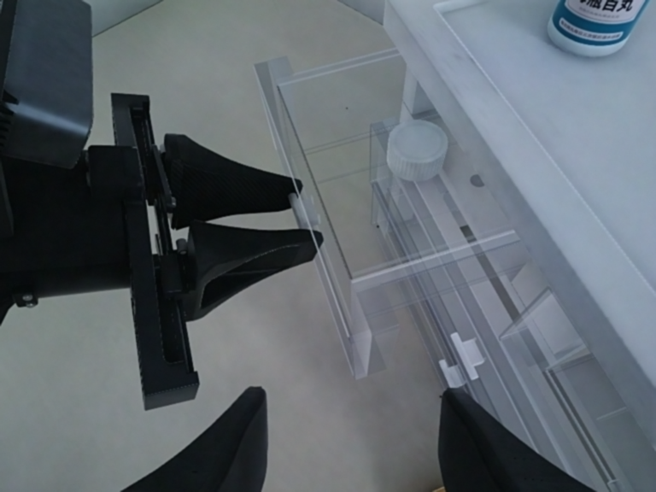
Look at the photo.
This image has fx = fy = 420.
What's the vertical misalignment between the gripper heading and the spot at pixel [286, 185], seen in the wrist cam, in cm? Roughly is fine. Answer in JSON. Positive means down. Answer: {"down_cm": -5}
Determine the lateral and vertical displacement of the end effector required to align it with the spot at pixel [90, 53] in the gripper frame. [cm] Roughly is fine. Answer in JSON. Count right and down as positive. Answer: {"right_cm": -9, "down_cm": -10}
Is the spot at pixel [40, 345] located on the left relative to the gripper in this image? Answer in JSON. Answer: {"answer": true}
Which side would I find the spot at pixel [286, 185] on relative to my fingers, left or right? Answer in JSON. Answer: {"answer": "left"}
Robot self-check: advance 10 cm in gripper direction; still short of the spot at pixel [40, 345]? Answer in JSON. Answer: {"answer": true}
